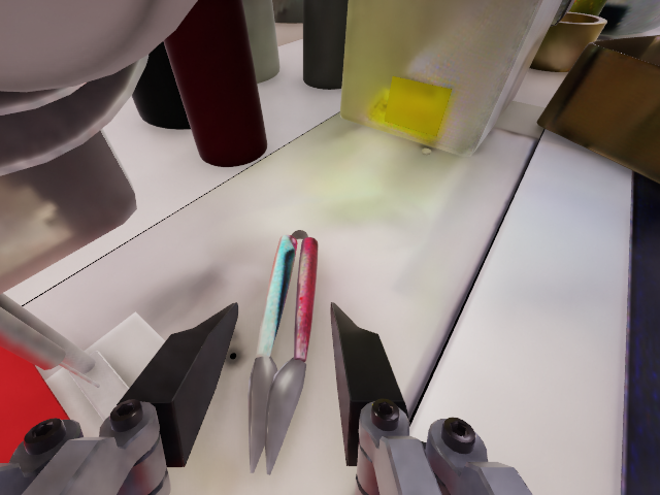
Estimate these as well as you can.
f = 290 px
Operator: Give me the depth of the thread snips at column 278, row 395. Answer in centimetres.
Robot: I'd say 10.2 cm.
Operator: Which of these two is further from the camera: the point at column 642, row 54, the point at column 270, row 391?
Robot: The point at column 642, row 54 is more distant.
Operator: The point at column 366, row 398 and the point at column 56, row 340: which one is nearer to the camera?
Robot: The point at column 366, row 398 is closer.
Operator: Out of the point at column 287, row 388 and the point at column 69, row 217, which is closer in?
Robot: the point at column 69, row 217
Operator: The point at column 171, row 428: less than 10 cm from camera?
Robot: Yes
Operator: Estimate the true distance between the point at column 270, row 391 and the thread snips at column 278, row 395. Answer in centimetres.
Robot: About 0.3 cm apart.
